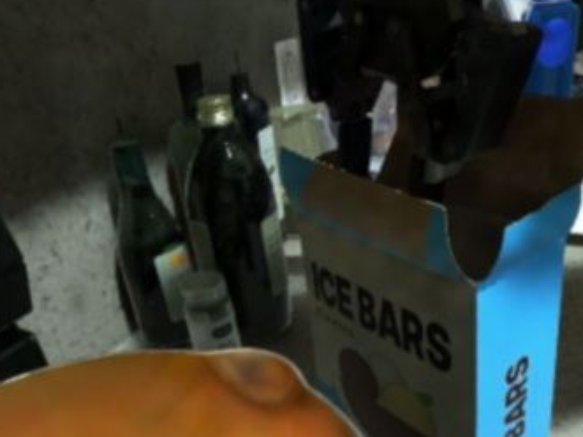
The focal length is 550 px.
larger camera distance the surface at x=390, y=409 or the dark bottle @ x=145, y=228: dark bottle @ x=145, y=228
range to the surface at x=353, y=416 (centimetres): 37
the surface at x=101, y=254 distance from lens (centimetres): 59
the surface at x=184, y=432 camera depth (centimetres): 27
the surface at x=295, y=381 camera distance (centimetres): 23
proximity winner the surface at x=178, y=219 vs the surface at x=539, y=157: surface at x=539, y=157
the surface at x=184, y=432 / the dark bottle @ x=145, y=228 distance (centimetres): 32
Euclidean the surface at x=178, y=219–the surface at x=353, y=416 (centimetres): 40
